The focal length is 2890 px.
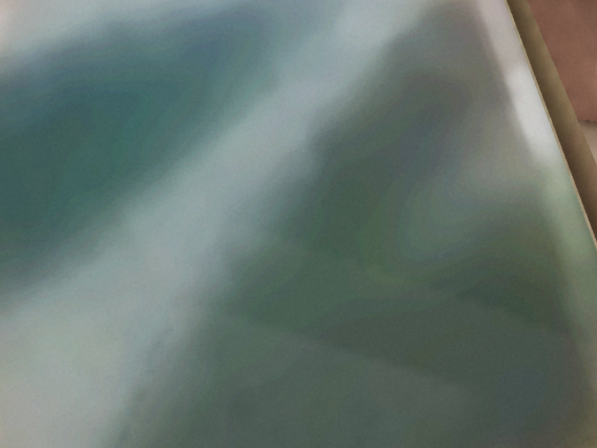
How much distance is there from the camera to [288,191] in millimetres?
397

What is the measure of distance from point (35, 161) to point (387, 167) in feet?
0.176

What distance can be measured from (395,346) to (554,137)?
39 millimetres

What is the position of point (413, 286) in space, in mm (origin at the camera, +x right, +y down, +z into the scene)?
(15, 8, 379)

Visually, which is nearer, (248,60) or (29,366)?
(29,366)

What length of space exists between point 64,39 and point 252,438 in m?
0.087

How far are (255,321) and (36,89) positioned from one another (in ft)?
0.206

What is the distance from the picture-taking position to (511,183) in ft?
1.267

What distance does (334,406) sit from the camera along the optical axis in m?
0.369

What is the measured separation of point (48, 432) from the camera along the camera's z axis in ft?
1.243

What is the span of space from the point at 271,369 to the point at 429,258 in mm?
26

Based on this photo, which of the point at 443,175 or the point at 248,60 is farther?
the point at 248,60

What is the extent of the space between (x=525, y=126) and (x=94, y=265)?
0.203 ft

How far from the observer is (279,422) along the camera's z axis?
36.9 cm

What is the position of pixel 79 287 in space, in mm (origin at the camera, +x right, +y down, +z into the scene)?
(-30, 9, 395)

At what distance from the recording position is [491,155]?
0.391 meters

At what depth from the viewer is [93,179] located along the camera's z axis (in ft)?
1.341

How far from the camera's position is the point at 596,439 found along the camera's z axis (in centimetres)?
35.4

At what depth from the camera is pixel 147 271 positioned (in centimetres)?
39.4

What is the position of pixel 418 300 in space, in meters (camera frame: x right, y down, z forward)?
(0.016, 0.010, 0.377)
